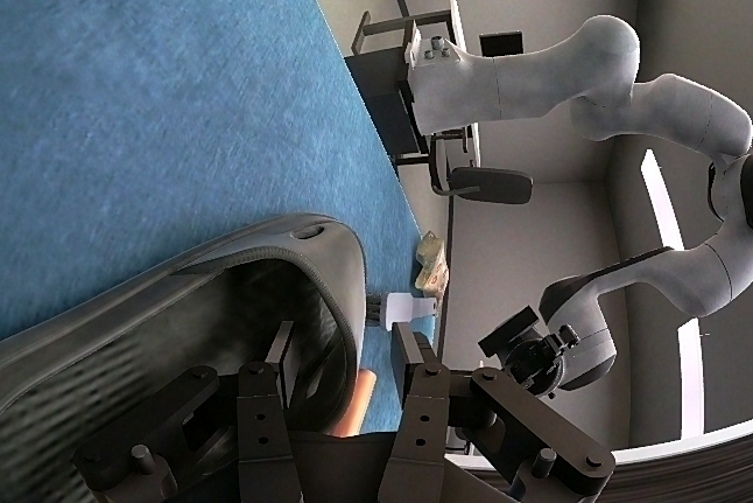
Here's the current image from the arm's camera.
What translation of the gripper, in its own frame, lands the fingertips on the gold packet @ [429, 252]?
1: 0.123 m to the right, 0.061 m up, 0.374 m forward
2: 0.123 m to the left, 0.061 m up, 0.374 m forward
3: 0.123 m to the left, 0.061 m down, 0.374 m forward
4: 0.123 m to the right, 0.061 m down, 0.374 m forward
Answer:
4: 0.123 m to the right, 0.061 m down, 0.374 m forward
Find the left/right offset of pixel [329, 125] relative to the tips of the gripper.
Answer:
0.015 m to the left.
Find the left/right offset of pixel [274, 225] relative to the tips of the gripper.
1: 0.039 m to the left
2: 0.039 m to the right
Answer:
1: 0.039 m to the left
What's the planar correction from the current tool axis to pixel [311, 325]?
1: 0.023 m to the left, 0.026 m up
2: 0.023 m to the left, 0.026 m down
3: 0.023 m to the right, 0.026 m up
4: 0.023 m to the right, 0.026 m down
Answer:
2: 0.023 m to the left, 0.026 m down
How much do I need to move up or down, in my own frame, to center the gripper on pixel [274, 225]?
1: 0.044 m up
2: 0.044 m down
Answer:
1: 0.044 m up
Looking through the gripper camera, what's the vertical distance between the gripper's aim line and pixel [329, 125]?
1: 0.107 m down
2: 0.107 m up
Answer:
2: 0.107 m up
